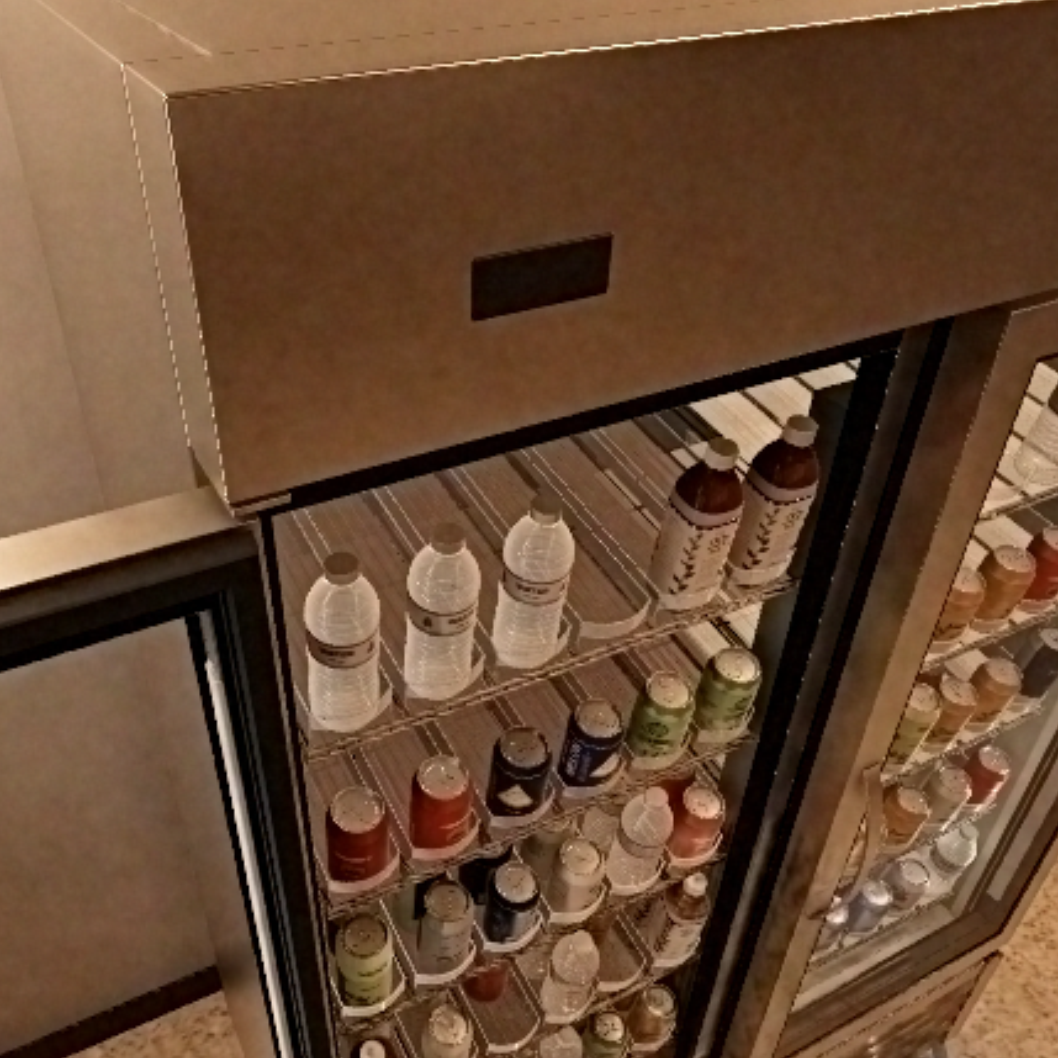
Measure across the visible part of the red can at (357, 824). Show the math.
Actual span: about 10.0 cm
Opposite edges: (357, 787), (357, 880)
Apparent span = 880 - 787 = 93 px
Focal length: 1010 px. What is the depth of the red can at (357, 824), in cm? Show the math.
Distance from the camera = focal length * actual span / apparent span = 1010 * 10.0 / 93 = 108.6 cm
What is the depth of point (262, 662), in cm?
65.4
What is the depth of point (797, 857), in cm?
135.0
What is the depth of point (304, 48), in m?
0.559
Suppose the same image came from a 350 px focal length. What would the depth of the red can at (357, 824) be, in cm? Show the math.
Distance from the camera = focal length * actual span / apparent span = 350 * 10.0 / 93 = 37.6 cm
